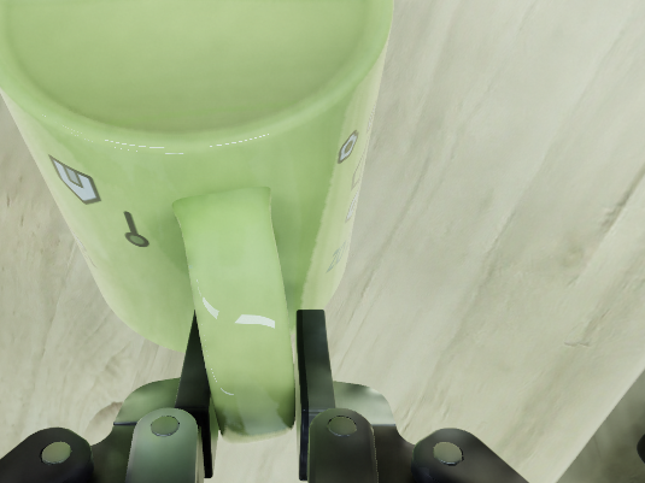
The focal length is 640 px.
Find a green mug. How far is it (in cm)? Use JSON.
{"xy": [185, 87], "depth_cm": 11.9}
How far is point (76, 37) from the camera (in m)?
0.125
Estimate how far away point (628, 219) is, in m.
0.322
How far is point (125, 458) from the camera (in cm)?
11.9
